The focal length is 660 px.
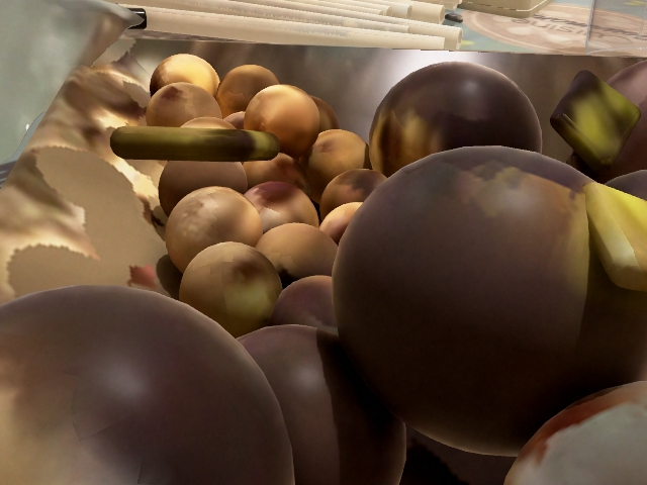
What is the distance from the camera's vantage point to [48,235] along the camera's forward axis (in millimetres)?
170

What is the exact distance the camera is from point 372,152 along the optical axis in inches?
9.04

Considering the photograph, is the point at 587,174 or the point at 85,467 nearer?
the point at 85,467

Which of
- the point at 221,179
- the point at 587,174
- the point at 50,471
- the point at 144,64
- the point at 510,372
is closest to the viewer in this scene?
the point at 50,471

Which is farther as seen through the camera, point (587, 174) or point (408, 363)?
point (587, 174)

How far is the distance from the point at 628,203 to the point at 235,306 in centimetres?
8.8

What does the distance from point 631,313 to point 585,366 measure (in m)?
0.01

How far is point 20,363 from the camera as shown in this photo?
7.4cm

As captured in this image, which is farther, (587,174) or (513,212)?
(587,174)

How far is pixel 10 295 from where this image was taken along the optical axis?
146 mm

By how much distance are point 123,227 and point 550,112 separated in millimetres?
191

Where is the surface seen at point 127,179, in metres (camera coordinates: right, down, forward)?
(-0.063, -0.020, 0.214)

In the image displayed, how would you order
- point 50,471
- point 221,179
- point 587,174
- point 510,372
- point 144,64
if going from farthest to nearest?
point 144,64
point 587,174
point 221,179
point 510,372
point 50,471

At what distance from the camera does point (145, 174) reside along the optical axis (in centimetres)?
22.4

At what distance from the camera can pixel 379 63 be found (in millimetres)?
296

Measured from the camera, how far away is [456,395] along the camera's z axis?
101 mm

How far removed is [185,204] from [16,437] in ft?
0.38

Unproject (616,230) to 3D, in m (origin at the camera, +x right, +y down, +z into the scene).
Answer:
(0.042, -0.002, 0.095)

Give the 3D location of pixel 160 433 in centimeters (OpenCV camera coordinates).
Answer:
(-1.8, 2.1, 7.3)

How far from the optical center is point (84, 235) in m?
0.18

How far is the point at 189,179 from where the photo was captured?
19.3 centimetres

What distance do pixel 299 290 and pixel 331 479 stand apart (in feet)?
0.20

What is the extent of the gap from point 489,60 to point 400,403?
0.748ft
